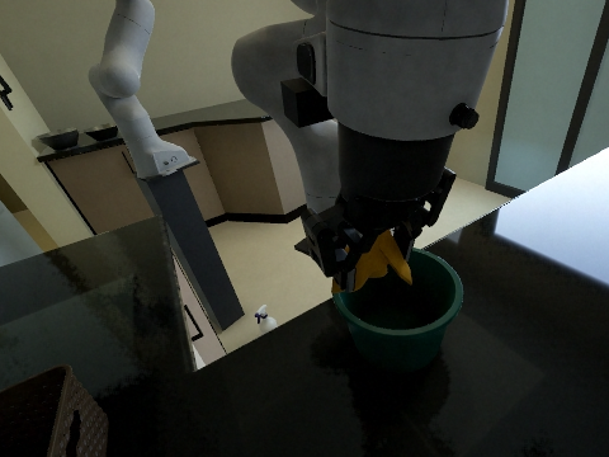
Prompt: How far back from the lens is point x=259, y=378 in inches?
Response: 16.5

Prompt: nearer the camera? point x=98, y=276 or point x=331, y=448
Response: point x=331, y=448

Prompt: Tell me the distance between point x=302, y=274 and point x=473, y=316. I need it in inches.
Response: 59.6

Prompt: In the actual world, point x=259, y=378 is how far from point x=594, y=187 in inches?
Response: 33.5

